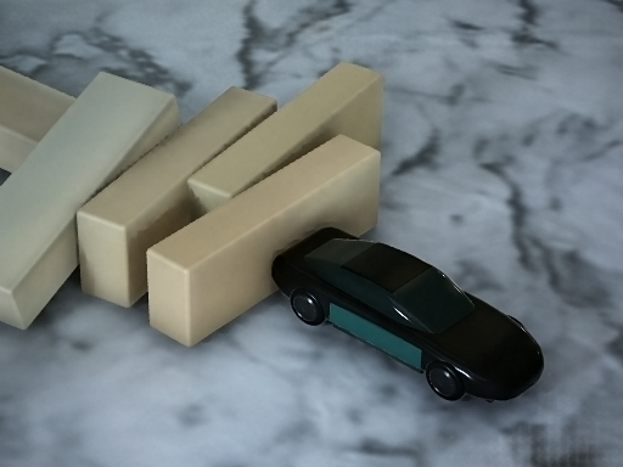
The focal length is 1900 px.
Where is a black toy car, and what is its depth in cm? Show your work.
Location: (402, 290)
Endpoints: (387, 355), (435, 266)
Apparent span = sqrt((435 - 387)^2 + (355 - 266)^2) = 101 px
Physical span: about 2.5 cm
Depth = focal length * physical span / apparent span = 1900 * 2.5 / 101 = 47.0 cm
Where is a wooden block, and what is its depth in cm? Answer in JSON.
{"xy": [239, 246], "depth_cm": 46.2}
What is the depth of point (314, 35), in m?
0.597
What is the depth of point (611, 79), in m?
0.577
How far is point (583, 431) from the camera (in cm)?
44.0
